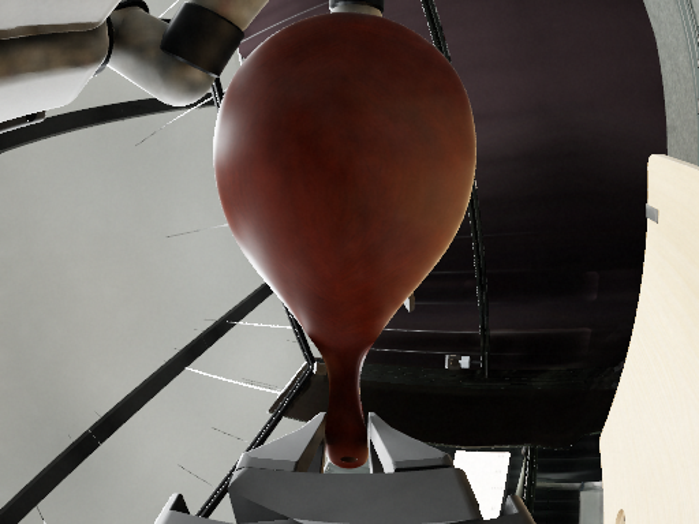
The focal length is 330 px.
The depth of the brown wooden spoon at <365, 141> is 0.074 m.
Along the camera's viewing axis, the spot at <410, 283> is 0.100 m out.
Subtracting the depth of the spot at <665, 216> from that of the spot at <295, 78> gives -0.217 m.
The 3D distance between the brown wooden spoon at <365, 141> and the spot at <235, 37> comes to 0.328 m.
